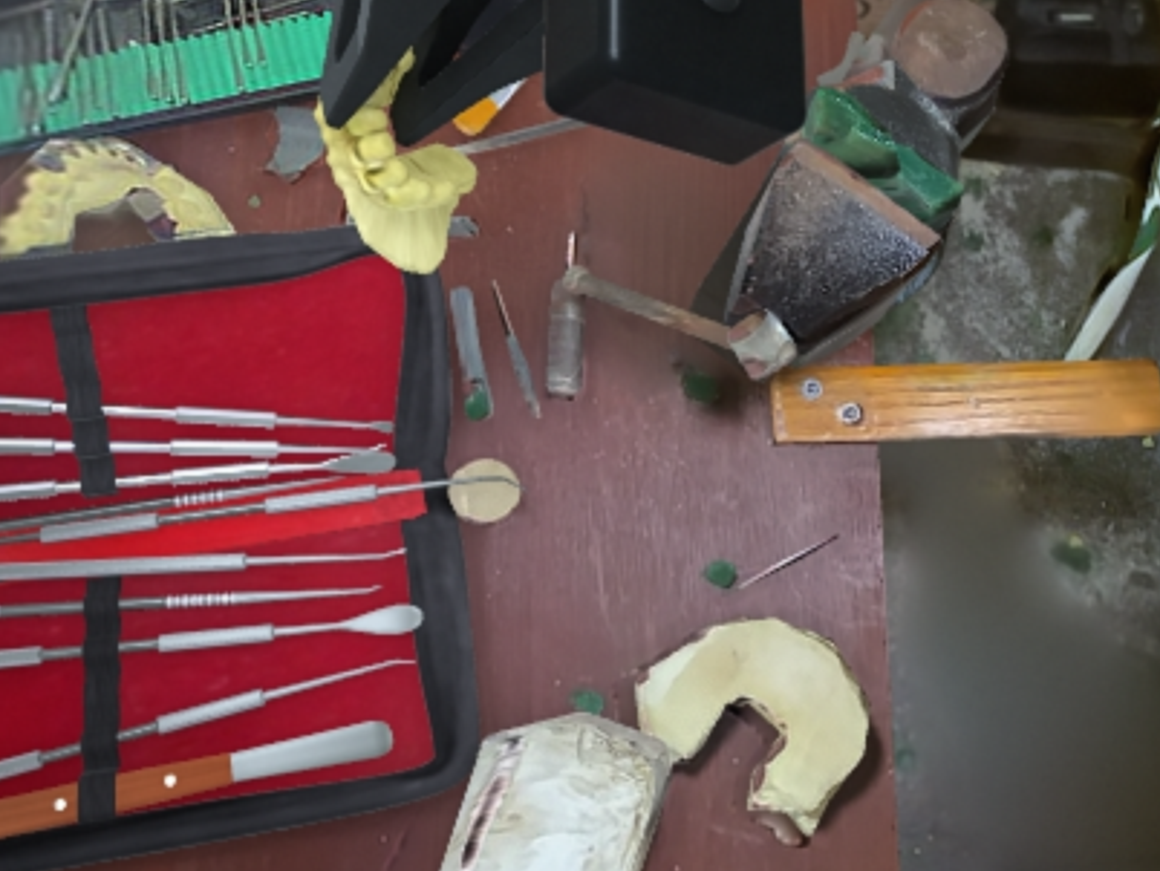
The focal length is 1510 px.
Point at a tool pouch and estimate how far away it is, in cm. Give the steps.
Position in the image: (434, 705)
Edge pixels: (132, 533), (166, 850)
Size in the image = √((166 - 132)² + (850 - 533)²) = 319 px
True size ≈ 9.4 cm
Distance = focal length · true size / size in the image = 1510 · 9.4 / 319 = 44.5 cm
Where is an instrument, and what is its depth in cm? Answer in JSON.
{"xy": [373, 742], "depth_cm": 45.3}
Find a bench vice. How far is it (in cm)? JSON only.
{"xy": [794, 304], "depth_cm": 45.9}
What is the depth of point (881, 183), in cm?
44.9
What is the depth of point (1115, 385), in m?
0.542
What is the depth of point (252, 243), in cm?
44.0
